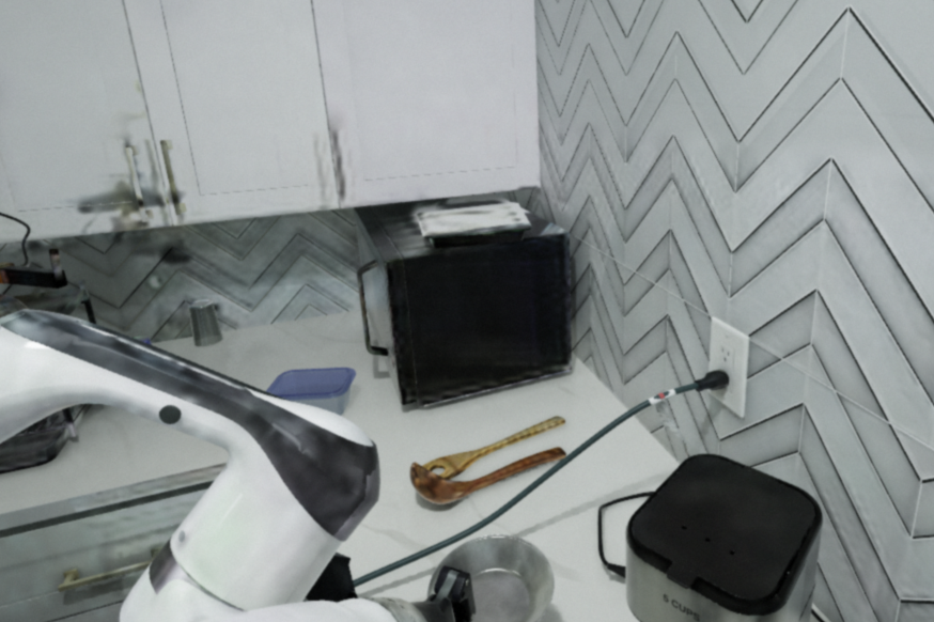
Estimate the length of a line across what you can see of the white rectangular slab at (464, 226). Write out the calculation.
Real size ≈ 21.6 cm
Opposite edges: (421, 231), (528, 220)
Apparent size = √((528 − 421)² + (231 − 220)²) = 108 px
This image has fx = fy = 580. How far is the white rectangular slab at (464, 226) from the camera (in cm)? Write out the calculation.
Distance = focal length × real size / apparent size = 580 × 21.6 / 108 = 116.0 cm
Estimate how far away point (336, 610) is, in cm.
35.3
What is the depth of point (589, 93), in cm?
112.9
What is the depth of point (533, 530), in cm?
85.6
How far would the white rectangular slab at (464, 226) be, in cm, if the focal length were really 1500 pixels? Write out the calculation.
Distance = focal length × real size / apparent size = 1500 × 21.6 / 108 = 300.0 cm
